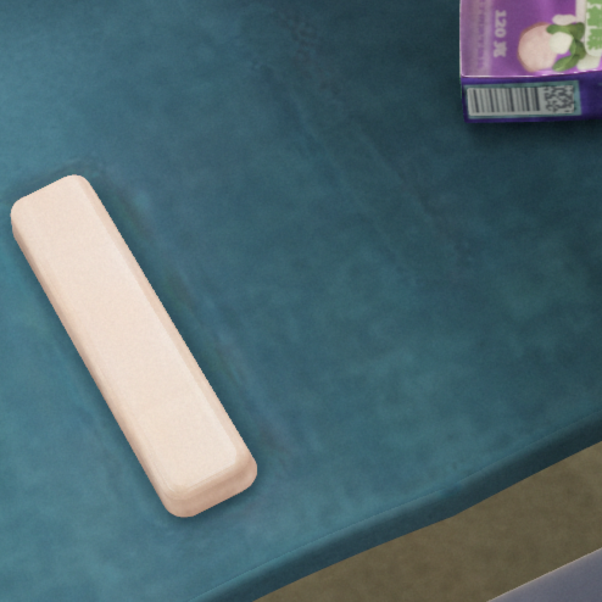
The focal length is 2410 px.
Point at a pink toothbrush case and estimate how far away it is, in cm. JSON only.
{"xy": [79, 260], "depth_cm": 112.7}
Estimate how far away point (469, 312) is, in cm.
109.5
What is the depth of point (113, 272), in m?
1.12
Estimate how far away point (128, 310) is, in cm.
110.7
